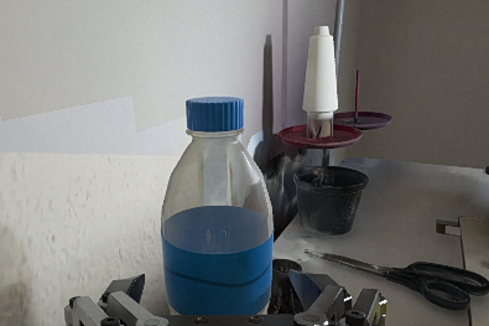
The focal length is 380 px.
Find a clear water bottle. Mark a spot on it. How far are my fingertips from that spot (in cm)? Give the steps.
Where the fingertips would meet: pixel (216, 273), depth ≈ 23.5 cm
Clear water bottle: pixel (212, 170), depth ≈ 18.7 cm
Forward = object depth - fingertip depth = 18.7 - 23.5 = -4.8 cm
Right of the fingertips ≈ -0.5 cm
Down from the fingertips ≈ -6.0 cm
Total distance = sqrt(forward^2 + right^2 + down^2) = sqrt((-4.8)^2 + (-0.5)^2 + (-6.0)^2) = 7.7 cm
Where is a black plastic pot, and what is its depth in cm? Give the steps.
Position in the image: (326, 213)
Edges: (297, 200), (359, 200)
Apparent size = 359 - 297 = 62 px
Real size ≈ 8.4 cm
Distance = focal length * real size / apparent size = 380 * 8.4 / 62 = 51.5 cm
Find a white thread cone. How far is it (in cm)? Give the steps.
Position in the image: (322, 52)
Edges: (320, 26), (320, 140)
Apparent size = 140 - 26 = 114 px
Real size ≈ 16.0 cm
Distance = focal length * real size / apparent size = 380 * 16.0 / 114 = 53.3 cm
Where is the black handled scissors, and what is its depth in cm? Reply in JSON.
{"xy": [420, 285], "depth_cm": 40.0}
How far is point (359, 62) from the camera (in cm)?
184.4
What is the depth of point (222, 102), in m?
0.18
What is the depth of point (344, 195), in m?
0.51
